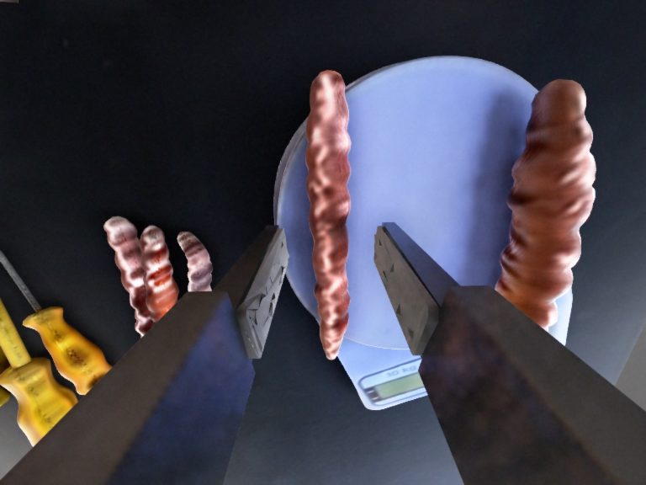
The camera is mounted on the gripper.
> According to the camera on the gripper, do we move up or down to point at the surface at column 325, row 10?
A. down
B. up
B
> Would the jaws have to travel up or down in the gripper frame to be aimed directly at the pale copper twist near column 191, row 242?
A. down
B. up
A
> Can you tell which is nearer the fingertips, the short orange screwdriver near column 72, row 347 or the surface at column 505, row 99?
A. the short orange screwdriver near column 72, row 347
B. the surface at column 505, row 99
B
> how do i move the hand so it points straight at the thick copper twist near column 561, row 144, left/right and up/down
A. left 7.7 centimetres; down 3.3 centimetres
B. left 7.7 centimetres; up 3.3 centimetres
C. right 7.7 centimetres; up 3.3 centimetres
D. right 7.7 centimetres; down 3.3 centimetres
C
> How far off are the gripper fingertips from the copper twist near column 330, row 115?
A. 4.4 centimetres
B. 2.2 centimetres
A
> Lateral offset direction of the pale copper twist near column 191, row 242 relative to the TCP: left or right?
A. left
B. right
A
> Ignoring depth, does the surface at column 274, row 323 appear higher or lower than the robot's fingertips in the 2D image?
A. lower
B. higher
A
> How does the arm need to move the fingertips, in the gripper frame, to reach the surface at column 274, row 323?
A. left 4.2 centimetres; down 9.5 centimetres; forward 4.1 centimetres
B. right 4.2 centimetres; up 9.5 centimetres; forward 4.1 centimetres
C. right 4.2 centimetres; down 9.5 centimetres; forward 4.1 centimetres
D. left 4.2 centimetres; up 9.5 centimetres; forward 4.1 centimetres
A
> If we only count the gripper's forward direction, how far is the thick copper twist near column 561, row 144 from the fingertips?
0.9 centimetres.
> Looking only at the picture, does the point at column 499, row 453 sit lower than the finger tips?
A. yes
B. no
A
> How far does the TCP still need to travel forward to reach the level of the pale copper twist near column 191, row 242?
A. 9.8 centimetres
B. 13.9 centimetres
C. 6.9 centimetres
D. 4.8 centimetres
D
